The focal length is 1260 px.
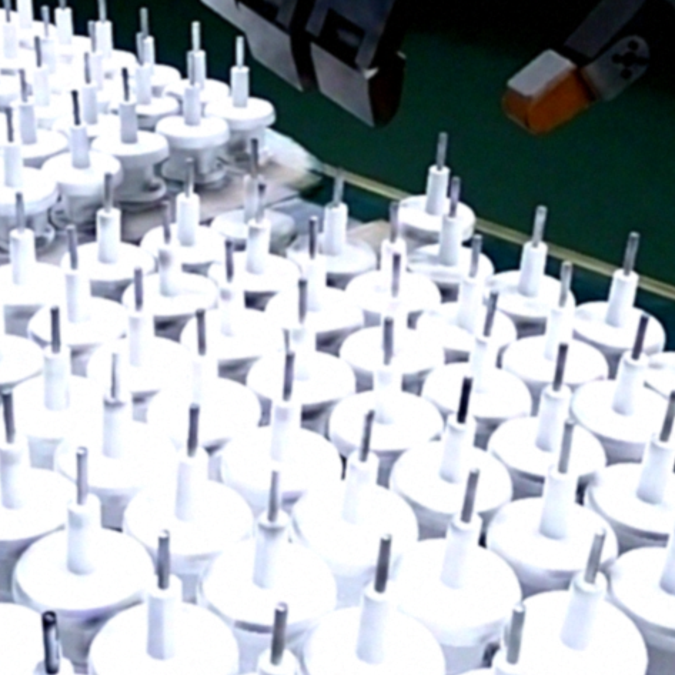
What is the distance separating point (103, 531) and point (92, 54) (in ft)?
1.192

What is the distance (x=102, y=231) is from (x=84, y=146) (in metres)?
0.095

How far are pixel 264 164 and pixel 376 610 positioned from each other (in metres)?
0.382

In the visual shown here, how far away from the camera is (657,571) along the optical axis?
0.340 meters

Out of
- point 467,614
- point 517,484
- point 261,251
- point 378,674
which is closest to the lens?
point 378,674

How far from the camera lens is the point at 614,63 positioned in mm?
519

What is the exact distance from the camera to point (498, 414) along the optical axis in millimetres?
403

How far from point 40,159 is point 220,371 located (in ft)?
0.652

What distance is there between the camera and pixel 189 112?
0.608 m

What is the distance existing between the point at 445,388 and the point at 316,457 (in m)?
0.057

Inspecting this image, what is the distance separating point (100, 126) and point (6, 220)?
0.307ft

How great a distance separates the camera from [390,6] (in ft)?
1.450

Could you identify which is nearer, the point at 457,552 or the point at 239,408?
the point at 457,552

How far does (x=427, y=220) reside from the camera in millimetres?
531

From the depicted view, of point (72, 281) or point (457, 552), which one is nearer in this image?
point (457, 552)

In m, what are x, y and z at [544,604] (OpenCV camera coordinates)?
(0.053, 0.069, 0.327)

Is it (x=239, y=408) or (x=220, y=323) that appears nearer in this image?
(x=239, y=408)

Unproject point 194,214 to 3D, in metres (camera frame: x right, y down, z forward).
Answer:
(-0.056, -0.048, 0.491)

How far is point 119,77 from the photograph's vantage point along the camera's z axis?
67.6cm

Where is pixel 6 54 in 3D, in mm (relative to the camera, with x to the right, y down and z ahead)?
(-182, -155, 690)

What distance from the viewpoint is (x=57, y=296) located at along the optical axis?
1.508ft

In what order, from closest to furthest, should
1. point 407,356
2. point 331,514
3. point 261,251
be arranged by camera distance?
point 331,514
point 407,356
point 261,251

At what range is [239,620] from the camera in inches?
12.47
